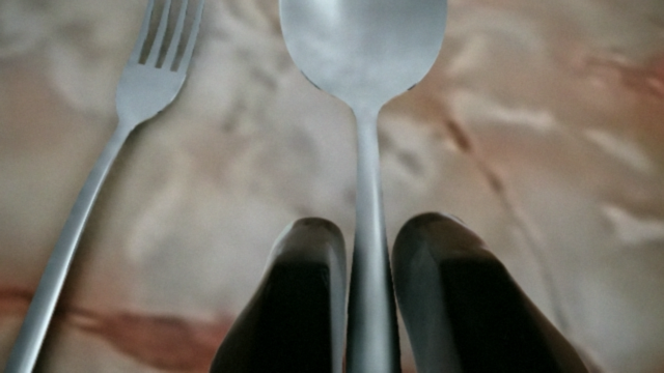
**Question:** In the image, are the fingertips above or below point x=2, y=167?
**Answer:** In the image, the fingertips are below point x=2, y=167.

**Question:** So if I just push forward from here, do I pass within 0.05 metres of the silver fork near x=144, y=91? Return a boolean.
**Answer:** false

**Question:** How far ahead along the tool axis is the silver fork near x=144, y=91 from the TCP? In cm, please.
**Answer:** The silver fork near x=144, y=91: 8.3 centimetres.

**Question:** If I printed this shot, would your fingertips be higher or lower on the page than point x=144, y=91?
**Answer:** The fingertips are lower in the shot.

